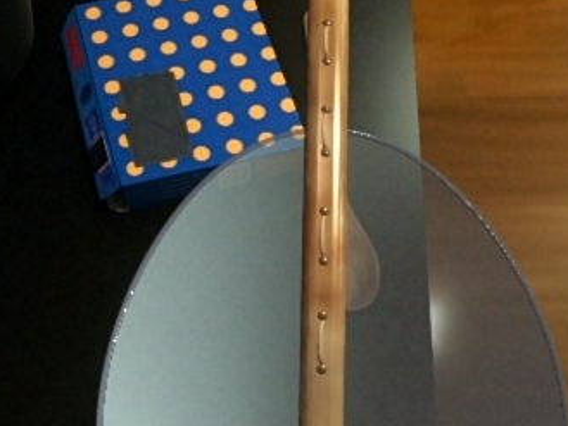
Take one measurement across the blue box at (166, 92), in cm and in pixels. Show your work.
True size: about 17.0 cm
Opposite edges: (79, 114), (279, 64)
Apparent size = sqrt((279 - 79)^2 + (114 - 64)^2) = 206 px
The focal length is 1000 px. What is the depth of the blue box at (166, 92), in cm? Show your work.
Distance from the camera = focal length * true size / apparent size = 1000 * 17.0 / 206 = 82.5 cm
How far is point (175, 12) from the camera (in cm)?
85.9
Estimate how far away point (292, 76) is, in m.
0.880
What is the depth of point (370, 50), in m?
0.895
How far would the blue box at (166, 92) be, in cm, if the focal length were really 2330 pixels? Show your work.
Distance from the camera = focal length * true size / apparent size = 2330 * 17.0 / 206 = 192.3 cm
